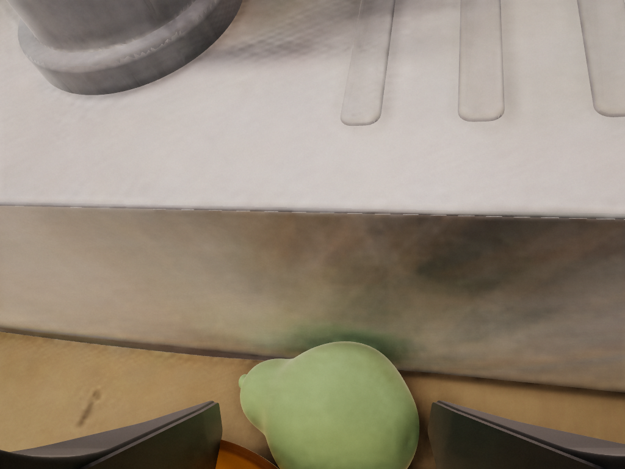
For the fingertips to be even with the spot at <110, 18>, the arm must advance 0.7cm.
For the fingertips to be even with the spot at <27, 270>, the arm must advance 1.4cm.
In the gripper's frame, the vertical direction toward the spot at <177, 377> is down.
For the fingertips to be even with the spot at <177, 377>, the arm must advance 3.5cm.
